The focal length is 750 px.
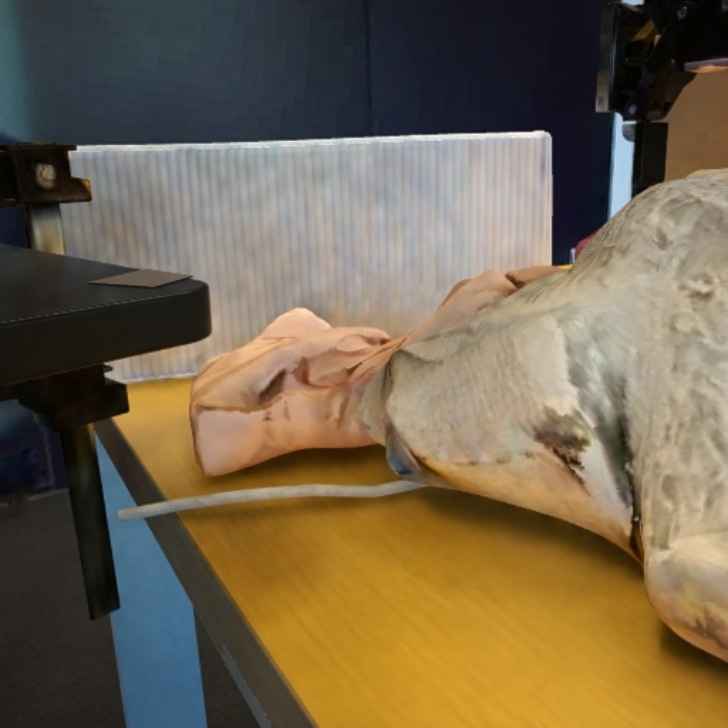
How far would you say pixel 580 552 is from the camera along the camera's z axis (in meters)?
0.289

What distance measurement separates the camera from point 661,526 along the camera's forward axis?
233 mm

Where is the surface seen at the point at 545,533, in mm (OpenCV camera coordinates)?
(74, 69, 303)

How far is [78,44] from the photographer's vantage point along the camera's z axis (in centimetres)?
182.7

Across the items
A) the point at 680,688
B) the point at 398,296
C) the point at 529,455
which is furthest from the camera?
the point at 398,296

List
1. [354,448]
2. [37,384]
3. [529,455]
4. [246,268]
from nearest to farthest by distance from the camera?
[529,455] < [37,384] < [354,448] < [246,268]

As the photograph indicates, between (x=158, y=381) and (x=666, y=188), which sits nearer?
(x=666, y=188)

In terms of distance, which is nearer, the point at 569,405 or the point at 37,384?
the point at 569,405

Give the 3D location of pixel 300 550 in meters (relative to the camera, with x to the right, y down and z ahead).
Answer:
(-0.025, 0.074, 0.297)

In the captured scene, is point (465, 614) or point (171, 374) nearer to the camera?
point (465, 614)

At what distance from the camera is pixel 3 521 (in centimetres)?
190.4

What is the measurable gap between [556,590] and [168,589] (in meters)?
0.527

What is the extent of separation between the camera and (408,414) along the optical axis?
309 mm

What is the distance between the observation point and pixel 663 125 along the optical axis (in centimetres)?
44.5

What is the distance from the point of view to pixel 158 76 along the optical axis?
6.358 feet

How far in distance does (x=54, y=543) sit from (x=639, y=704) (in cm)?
180.5

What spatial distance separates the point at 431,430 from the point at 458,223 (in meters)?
0.289

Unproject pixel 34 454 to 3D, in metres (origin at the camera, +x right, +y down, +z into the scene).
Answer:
(-0.879, 0.241, 1.992)

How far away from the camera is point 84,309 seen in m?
0.202

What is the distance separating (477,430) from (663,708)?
0.371 feet

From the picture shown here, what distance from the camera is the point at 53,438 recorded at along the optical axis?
6.585 ft

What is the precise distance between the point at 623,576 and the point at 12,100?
6.266 ft

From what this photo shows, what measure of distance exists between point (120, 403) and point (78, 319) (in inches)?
7.45
